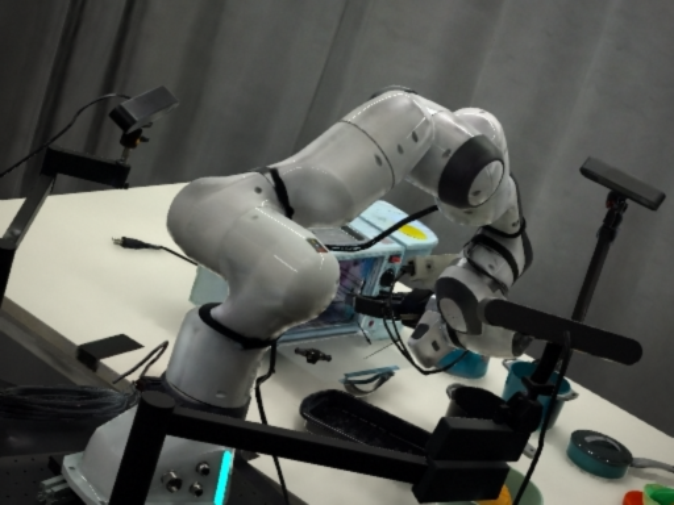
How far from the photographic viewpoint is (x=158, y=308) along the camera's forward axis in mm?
2706

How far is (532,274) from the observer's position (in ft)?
10.603

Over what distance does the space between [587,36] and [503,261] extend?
2.927 feet

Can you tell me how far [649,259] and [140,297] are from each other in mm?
1030

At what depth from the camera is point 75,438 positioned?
2.115 metres

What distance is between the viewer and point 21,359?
12.834 ft

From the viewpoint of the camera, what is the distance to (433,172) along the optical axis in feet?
6.617

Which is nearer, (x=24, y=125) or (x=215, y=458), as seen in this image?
(x=215, y=458)

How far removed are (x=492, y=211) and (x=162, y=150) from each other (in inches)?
64.26

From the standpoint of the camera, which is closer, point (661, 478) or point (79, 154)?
point (79, 154)

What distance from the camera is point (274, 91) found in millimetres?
3544

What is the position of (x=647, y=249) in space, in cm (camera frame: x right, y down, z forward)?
(61.6, -0.7, 307.2)

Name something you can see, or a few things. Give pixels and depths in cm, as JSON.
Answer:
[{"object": "teal frying pan", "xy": [643, 463], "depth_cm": 267.0}]

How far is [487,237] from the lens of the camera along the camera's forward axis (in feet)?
7.883

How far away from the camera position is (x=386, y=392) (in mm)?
2674

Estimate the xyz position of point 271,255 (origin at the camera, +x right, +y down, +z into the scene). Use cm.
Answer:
(-7.6, 0.4, 180.4)

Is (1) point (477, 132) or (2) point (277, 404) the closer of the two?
(1) point (477, 132)

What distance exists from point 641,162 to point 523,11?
409 mm
